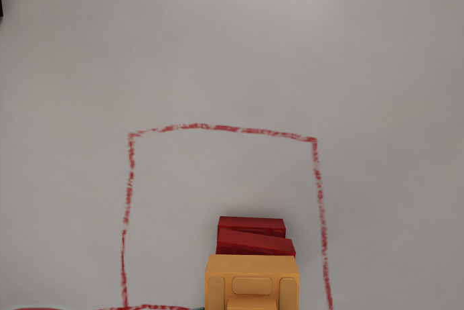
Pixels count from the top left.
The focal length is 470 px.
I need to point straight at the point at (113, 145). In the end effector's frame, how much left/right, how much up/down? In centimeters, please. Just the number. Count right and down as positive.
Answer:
[-6.6, -5.4]
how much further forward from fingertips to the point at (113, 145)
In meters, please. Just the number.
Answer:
0.073
